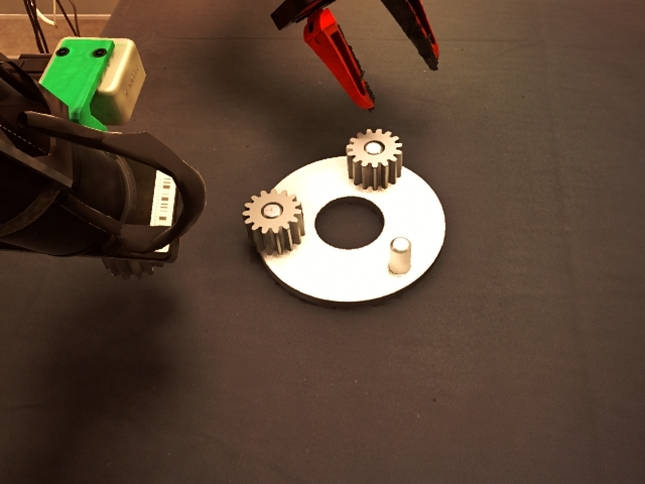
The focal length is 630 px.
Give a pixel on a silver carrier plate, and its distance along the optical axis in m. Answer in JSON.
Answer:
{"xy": [317, 276], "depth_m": 0.432}

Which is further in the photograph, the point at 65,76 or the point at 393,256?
the point at 393,256

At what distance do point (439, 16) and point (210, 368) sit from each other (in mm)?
422

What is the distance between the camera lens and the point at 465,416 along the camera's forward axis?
0.372m

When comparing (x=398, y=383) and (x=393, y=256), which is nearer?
(x=398, y=383)

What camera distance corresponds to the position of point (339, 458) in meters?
0.362

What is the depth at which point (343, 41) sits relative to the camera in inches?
17.23

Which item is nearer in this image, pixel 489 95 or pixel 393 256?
pixel 393 256

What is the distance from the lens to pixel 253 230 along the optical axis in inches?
16.91

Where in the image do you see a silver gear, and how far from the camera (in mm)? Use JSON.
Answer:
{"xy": [260, 227], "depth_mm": 432}

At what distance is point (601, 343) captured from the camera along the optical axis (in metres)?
0.395

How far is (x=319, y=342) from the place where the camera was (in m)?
0.410

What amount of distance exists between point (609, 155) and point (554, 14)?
196mm

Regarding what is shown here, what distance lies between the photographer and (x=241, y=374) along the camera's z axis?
0.400 m

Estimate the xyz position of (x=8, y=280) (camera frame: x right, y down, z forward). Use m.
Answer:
(-0.229, 0.028, 0.460)

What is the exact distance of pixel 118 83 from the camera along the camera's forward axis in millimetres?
313

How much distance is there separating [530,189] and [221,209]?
0.237 metres

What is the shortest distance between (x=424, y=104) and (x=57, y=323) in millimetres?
341

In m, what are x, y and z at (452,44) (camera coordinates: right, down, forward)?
(0.122, -0.186, 0.597)
